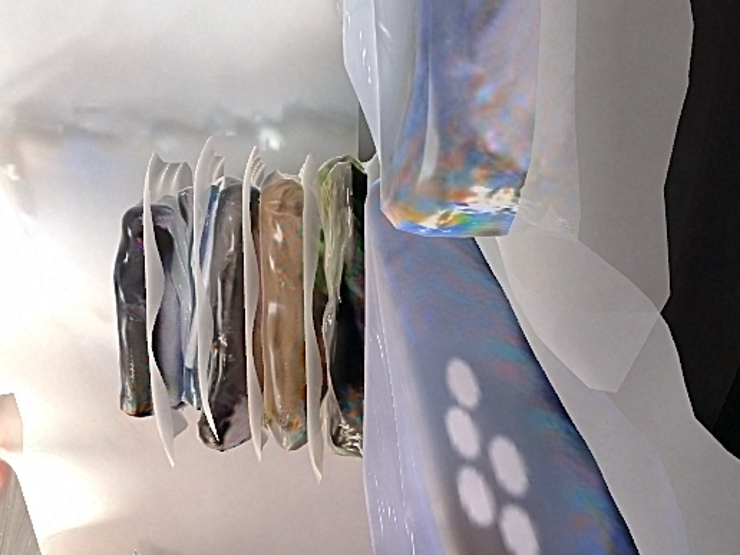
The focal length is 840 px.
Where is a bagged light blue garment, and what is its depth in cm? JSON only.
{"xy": [198, 215], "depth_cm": 52.2}
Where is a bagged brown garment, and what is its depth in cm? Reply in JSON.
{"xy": [297, 205], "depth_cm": 51.9}
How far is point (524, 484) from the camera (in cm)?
14.1
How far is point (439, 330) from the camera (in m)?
0.196
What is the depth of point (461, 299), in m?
0.209
